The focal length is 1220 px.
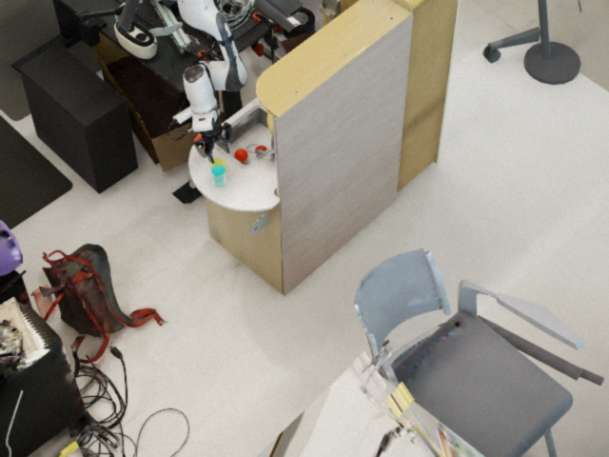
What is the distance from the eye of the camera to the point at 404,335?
4.381m

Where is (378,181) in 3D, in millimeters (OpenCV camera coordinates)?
(274, -175, 4520)

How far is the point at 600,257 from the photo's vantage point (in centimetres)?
458.5

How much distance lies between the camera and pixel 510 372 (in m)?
3.659

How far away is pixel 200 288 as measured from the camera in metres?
4.508

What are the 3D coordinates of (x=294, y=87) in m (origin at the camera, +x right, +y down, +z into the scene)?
(-0.031, -0.438, 3.765)

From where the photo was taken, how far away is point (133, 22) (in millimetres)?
4236

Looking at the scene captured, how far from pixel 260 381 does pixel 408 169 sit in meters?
1.041

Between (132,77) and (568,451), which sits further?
(132,77)

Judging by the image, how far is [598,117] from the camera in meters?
5.010

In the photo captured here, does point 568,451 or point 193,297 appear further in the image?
point 193,297

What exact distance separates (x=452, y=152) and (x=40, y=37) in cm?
186.9

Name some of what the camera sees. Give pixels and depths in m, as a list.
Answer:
- headset (140, 35): 4.208 m
- bag (94, 291): 4.235 m

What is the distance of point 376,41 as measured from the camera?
388.8 centimetres

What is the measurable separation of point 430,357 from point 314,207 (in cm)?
79.8

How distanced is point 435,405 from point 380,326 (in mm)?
284

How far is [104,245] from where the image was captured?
15.184ft

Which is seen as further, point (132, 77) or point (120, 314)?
point (132, 77)
